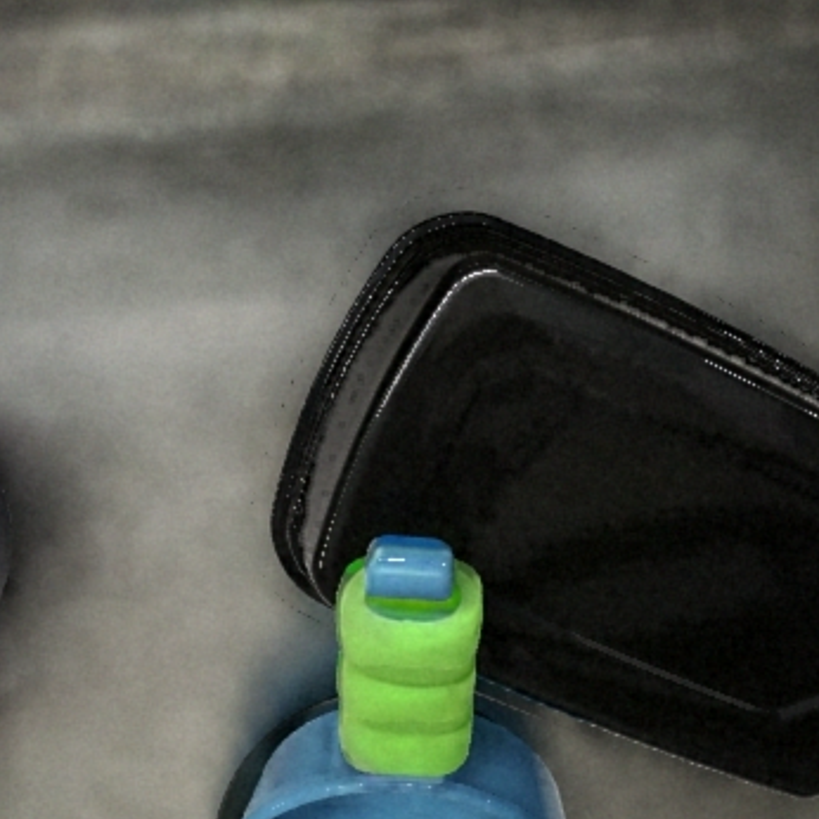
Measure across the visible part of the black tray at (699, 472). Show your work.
Physical size: about 13.3 cm
Edges: (535, 702), (714, 317)
Size in the image = sqrt((714 - 535)^2 + (702 - 317)^2) = 425 px
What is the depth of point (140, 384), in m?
0.261
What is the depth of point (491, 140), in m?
0.261
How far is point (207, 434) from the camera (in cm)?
26.6
